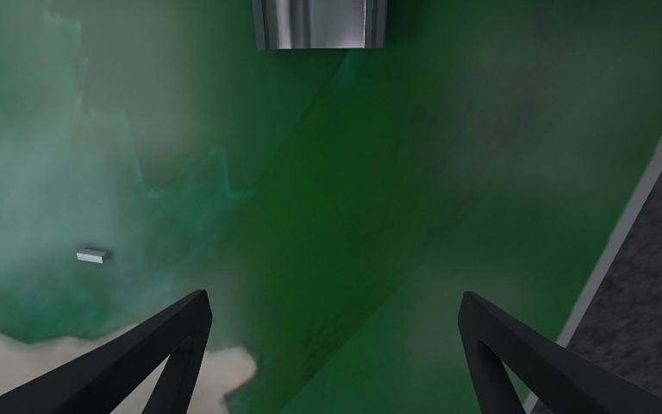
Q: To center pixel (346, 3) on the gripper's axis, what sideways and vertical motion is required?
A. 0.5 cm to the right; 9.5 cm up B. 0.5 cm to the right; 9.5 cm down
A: A. 0.5 cm to the right; 9.5 cm up
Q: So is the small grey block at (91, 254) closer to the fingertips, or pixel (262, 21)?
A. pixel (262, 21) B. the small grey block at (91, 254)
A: A. pixel (262, 21)
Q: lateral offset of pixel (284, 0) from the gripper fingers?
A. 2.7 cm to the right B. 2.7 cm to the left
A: B. 2.7 cm to the left
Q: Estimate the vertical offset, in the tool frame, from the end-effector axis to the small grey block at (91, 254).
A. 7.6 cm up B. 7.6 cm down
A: B. 7.6 cm down
